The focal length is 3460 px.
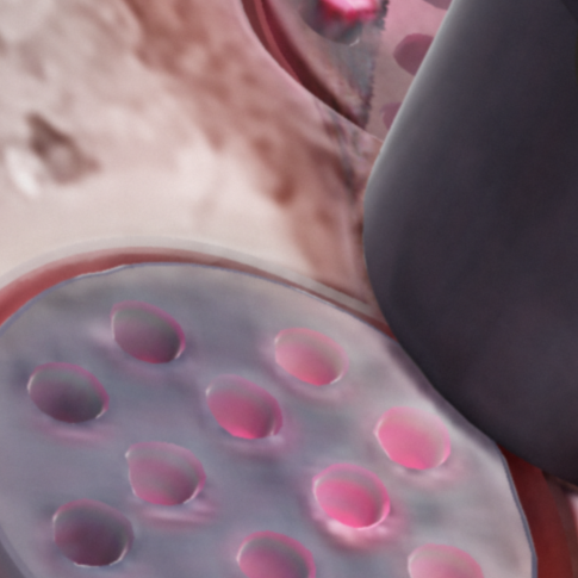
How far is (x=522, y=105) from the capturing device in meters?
0.56

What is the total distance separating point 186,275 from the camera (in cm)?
59.3

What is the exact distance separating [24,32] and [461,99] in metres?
0.08

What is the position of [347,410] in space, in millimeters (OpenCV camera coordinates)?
(10, 21, 584)

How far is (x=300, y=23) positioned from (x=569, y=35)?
130 mm

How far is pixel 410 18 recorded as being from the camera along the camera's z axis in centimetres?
67.9

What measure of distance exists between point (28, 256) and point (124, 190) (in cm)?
2.5

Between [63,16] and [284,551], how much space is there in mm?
113

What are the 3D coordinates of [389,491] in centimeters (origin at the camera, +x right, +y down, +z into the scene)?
(1.7, 3.4, 57.4)

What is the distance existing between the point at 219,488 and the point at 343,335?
49mm

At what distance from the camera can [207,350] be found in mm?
582

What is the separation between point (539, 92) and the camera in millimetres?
550

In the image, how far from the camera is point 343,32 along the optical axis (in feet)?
2.22

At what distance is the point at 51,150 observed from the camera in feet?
1.96

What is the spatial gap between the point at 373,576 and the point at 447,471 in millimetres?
31

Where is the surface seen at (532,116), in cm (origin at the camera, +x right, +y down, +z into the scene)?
(3.9, -2.8, 55.3)

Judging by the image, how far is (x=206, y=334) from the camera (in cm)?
58.5

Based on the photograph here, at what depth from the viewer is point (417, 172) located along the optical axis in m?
0.59
